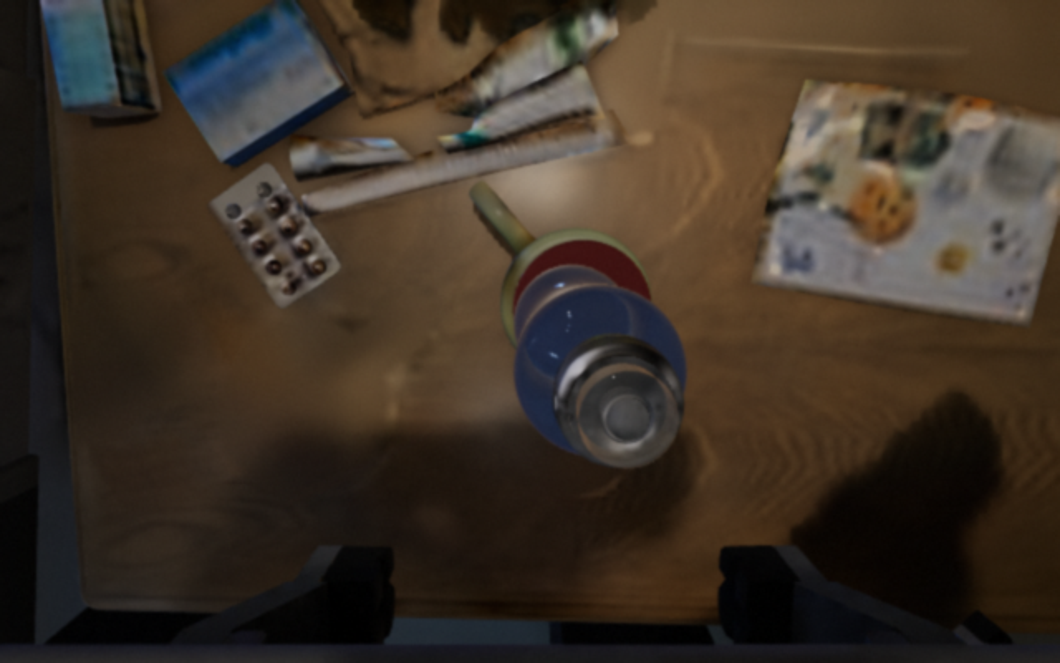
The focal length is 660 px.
Question: Does the medicine blister pack @ <272, 211> fit in 45 mm of space side to side?
Answer: No.

Question: What is the maximum extent of the medicine blister pack @ <272, 211>? Answer in a sentence.
Answer: In the real world, the longest dimension of the medicine blister pack @ <272, 211> is about 96 mm.

Question: What's the distance from my viewpoint to the medicine blister pack @ <272, 211>? Answer in a sentence.
Answer: The medicine blister pack @ <272, 211> appears at a camera distance of 491 mm.

